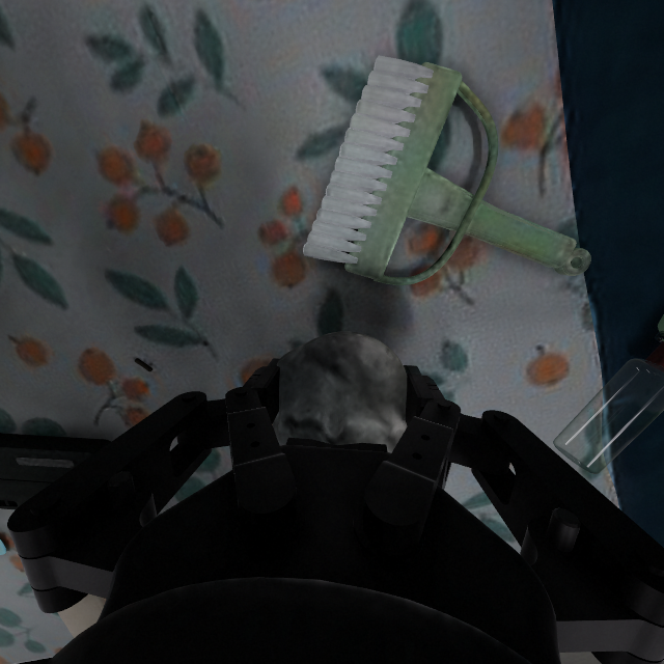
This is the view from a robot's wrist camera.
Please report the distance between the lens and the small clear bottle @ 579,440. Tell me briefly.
The distance from the camera to the small clear bottle @ 579,440 is 17.8 centimeters.
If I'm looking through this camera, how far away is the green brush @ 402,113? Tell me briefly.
Measured from the camera, the green brush @ 402,113 is 13.7 centimeters away.
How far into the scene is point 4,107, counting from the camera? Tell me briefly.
From the lens, point 4,107 is about 16.1 centimeters away.
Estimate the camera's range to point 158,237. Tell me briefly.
In this image, the depth of point 158,237 is roughly 17.7 centimeters.
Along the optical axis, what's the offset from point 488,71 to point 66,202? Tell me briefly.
Compared with point 488,71, point 66,202 is farther from the lens by 3.0 centimeters.
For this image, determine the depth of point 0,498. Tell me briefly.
The estimated depth of point 0,498 from the camera is 22.6 centimeters.
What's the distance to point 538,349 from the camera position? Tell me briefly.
Measured from the camera, point 538,349 is 18.3 centimeters away.
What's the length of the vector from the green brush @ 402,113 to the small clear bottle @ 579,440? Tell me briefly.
The green brush @ 402,113 and the small clear bottle @ 579,440 sit about 21.6 centimeters from each other.
